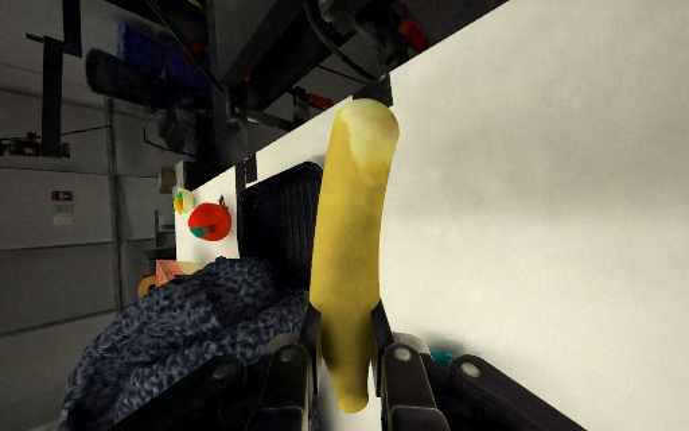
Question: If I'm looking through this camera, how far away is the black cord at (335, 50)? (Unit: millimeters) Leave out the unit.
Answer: 260

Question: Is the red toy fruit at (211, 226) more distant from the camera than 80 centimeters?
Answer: No

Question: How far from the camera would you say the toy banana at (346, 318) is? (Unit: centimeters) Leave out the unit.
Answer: 9.9

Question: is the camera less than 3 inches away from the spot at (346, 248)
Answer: No

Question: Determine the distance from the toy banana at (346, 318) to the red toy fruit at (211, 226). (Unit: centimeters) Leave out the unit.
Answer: 47.2

